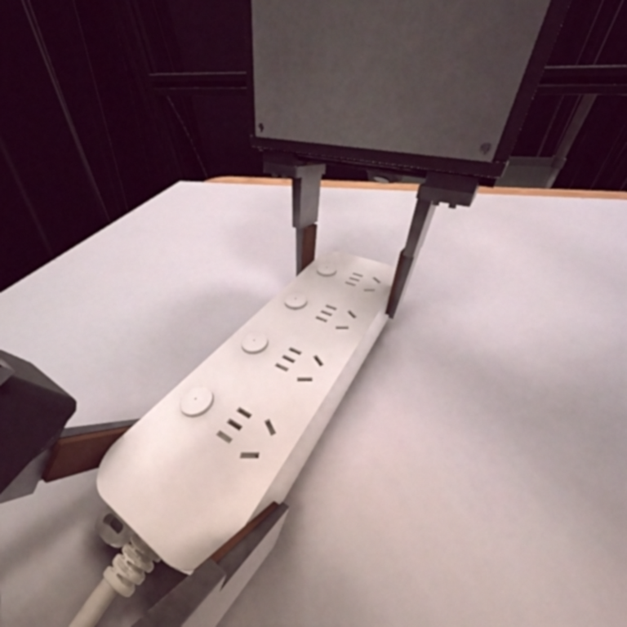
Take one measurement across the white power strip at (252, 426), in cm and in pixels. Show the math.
True span ≈ 7.2 cm
Endpoints: (197, 366), (297, 475)
Apparent span = √((297 - 197)² + (475 - 366)²) = 148 px
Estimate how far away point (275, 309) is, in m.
0.182
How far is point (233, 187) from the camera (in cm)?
45.1
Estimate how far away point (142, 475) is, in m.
0.110
